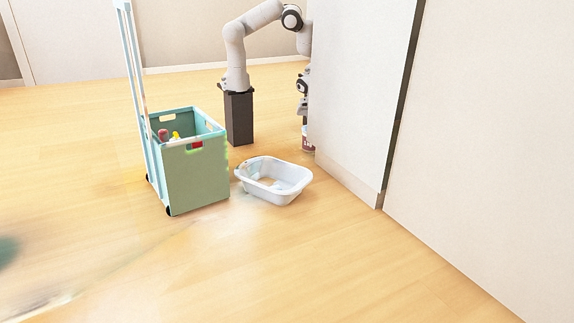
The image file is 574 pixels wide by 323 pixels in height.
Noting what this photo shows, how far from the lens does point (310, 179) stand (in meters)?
1.676

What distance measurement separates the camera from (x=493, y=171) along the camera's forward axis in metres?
1.132

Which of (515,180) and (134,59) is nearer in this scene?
(515,180)

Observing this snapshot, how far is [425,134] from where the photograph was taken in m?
1.339

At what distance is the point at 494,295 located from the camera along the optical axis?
4.013ft

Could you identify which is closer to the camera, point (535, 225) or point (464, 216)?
point (535, 225)

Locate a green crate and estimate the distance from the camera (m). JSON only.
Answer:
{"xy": [195, 178], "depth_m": 1.523}

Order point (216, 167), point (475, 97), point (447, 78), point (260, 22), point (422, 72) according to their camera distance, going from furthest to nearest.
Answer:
point (260, 22)
point (216, 167)
point (422, 72)
point (447, 78)
point (475, 97)

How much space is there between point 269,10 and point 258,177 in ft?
2.918

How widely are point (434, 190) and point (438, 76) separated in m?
0.442

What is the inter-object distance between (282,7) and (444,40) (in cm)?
94.5

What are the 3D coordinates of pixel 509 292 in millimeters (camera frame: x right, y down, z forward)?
(761, 449, 1170)

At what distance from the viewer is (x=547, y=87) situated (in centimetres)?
94.5

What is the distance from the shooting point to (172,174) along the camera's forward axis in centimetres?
145.2

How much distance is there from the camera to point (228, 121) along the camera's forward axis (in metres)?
2.158

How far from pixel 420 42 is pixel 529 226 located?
72.3 cm

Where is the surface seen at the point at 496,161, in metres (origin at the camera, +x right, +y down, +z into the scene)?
(0.682, -0.001, 1.113)

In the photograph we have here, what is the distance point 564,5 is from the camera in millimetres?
873
